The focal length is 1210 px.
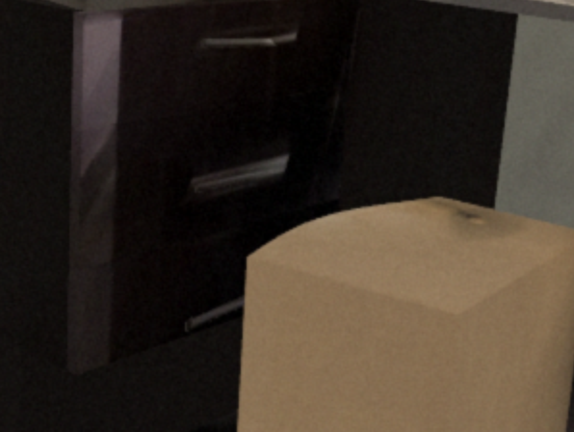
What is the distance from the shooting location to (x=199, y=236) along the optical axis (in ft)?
5.12

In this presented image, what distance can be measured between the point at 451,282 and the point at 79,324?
1.461ft

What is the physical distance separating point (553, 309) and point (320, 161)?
408 mm

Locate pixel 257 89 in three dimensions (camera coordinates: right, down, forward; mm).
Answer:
(-39, -165, 1575)

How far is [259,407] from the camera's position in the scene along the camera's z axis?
1410 mm

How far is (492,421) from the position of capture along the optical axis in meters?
1.39

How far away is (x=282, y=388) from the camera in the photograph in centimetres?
138.7

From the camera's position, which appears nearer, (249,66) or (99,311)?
(99,311)

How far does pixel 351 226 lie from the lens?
1.50 meters

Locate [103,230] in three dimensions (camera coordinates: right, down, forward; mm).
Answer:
(-219, 17, 1430)

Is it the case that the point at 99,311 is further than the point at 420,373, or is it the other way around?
the point at 99,311

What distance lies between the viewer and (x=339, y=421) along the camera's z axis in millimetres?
1356

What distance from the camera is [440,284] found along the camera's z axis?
132.9cm

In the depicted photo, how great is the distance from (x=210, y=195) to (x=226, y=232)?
0.07 m

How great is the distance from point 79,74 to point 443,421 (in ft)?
1.81

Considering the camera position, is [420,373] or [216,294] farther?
[216,294]

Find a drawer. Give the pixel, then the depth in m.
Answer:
(270, 47), 1.574 m

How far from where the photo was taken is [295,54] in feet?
5.30
